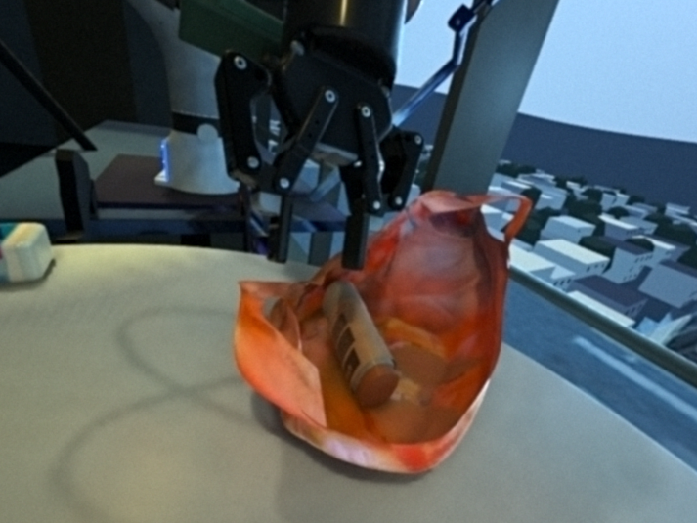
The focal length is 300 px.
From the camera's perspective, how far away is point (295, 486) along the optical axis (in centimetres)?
17.7

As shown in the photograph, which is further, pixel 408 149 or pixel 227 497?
pixel 408 149

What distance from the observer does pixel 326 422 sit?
8.47 inches

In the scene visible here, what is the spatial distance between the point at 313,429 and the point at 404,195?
156 millimetres

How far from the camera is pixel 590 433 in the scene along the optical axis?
0.246 meters

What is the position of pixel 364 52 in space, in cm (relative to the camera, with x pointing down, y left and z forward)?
(-11.7, -0.9, 17.0)

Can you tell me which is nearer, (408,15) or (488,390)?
(408,15)

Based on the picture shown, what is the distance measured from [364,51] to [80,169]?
451 millimetres

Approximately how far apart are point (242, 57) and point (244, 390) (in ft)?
0.702

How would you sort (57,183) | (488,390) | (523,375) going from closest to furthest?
(488,390) < (523,375) < (57,183)

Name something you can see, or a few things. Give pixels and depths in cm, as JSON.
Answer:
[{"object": "white cylindrical container", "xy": [354, 327], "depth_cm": 24.8}]

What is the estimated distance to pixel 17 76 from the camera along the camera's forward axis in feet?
1.982

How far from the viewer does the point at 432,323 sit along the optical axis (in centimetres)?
32.6

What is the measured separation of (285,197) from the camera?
170 mm

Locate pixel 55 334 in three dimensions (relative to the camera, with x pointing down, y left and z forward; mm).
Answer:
(59, 236, 244)

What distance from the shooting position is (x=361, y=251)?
20.0 cm

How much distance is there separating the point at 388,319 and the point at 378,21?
0.859ft

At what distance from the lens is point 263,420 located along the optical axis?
0.685 feet
